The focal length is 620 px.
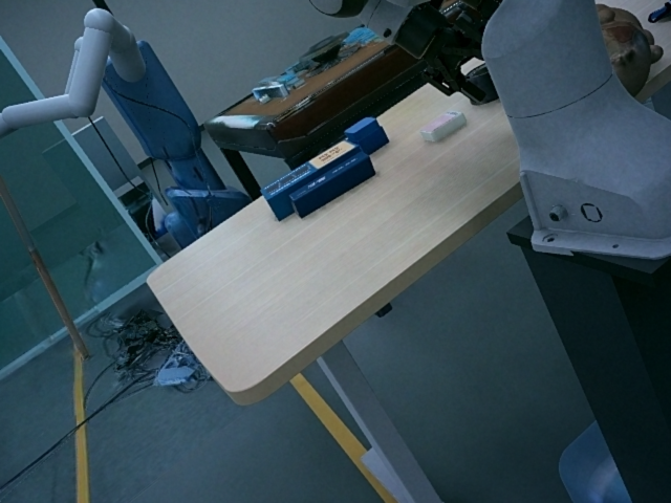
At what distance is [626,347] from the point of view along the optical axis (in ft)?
2.252

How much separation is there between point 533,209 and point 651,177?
0.440 feet

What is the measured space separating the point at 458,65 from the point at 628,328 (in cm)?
52.1

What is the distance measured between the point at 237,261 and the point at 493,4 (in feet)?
2.057

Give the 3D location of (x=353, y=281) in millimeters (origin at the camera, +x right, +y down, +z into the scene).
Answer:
(25, 41, 847)

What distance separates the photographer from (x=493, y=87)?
1179mm

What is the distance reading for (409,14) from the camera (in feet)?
3.061

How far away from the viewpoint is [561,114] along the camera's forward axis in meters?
0.600

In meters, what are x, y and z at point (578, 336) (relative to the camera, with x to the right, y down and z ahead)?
(0.298, 0.105, 0.767)

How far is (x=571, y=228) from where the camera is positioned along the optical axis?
651 mm

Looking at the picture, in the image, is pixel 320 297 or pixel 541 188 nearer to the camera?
pixel 541 188

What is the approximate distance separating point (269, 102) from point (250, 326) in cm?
164.4

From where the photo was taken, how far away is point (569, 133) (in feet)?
1.978

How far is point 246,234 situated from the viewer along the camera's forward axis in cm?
125.0

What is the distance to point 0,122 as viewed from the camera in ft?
6.078

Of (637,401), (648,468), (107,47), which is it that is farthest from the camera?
(107,47)

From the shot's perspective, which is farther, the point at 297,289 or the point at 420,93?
the point at 420,93
